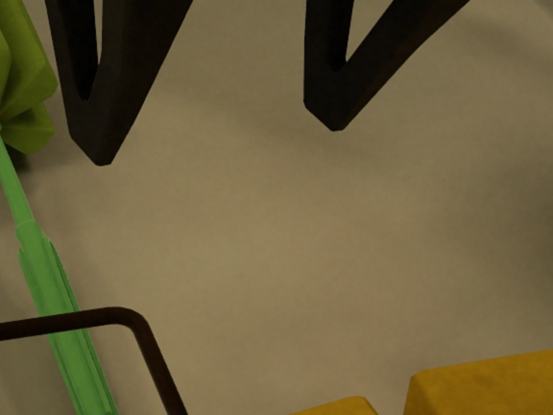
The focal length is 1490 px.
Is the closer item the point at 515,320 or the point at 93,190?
the point at 515,320

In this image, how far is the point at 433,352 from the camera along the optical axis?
0.47 meters

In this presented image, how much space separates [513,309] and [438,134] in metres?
0.11

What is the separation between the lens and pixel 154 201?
525 millimetres

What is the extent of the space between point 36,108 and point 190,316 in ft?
0.34

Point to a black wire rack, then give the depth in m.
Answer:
(136,324), 0.346 m

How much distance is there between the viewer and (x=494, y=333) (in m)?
0.48

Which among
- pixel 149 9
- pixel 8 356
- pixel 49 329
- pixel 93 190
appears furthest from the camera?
pixel 93 190

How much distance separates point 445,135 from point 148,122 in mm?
115

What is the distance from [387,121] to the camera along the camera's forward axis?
0.58m

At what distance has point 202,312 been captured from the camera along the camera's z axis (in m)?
0.48

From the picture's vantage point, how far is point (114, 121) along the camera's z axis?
1.059 feet

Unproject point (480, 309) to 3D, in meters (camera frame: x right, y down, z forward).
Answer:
(0.067, 0.034, 0.491)

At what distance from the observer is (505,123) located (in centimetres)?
58.8

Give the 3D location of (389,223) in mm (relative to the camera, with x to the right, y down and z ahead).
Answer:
(40, 6, 526)

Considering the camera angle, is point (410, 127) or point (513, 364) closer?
point (513, 364)

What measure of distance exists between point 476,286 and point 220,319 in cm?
9.0

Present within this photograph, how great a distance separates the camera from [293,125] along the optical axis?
1.880 feet
